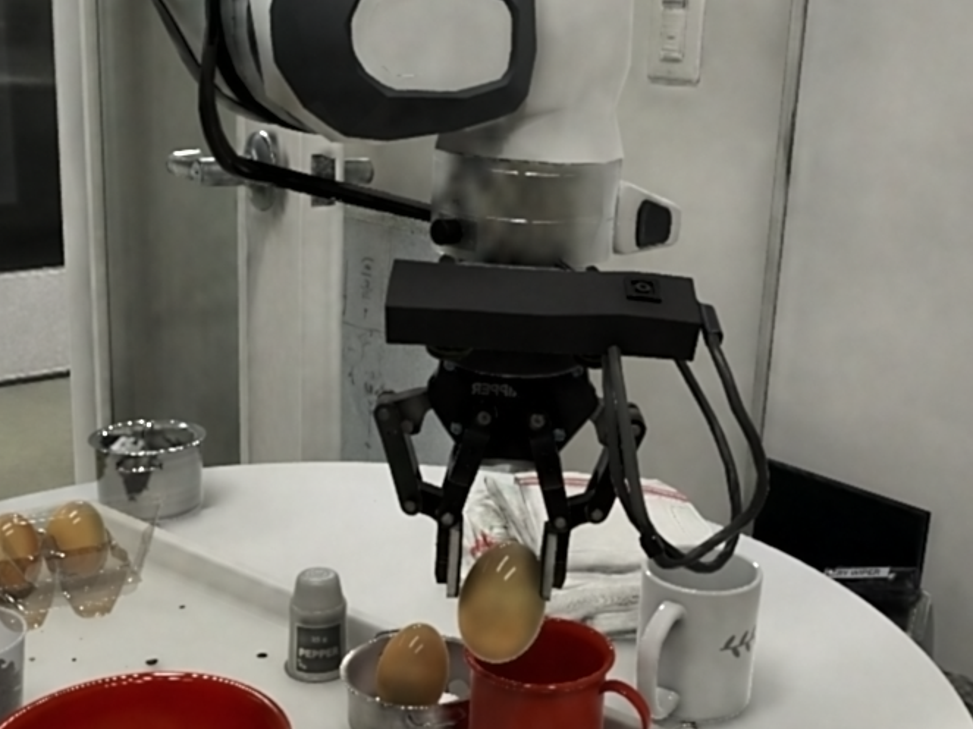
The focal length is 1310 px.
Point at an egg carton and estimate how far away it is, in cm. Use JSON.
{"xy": [118, 533], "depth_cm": 85.3}
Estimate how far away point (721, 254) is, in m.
1.428
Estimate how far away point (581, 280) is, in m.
0.555
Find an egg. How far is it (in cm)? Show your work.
Position in the image: (499, 622)
Edges: (501, 542), (501, 662)
Apparent size = 662 - 542 = 120 px
Physical size ≈ 6.1 cm
Distance from the camera = focal length · physical size / apparent size = 1310 · 6.1 / 120 = 66.6 cm
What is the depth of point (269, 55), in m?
0.517
